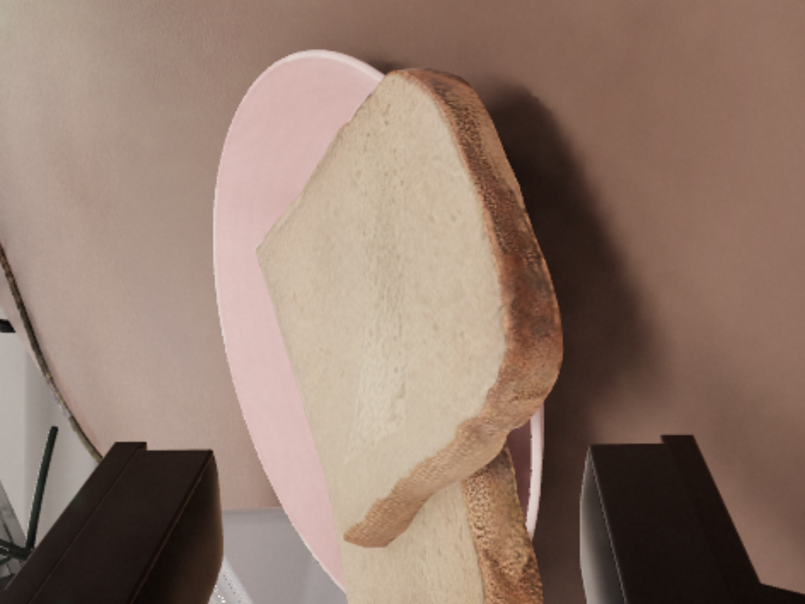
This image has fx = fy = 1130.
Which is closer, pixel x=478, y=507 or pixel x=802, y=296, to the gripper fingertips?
pixel x=802, y=296
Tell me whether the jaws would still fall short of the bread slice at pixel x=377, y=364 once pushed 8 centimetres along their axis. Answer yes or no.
yes
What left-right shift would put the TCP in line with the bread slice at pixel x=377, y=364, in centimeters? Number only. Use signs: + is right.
-1.7
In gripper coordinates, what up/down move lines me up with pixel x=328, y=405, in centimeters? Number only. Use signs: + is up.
-5.9
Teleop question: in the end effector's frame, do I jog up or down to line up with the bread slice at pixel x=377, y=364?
down
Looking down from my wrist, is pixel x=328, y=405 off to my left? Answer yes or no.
yes
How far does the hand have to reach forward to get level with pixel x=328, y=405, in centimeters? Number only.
18.1
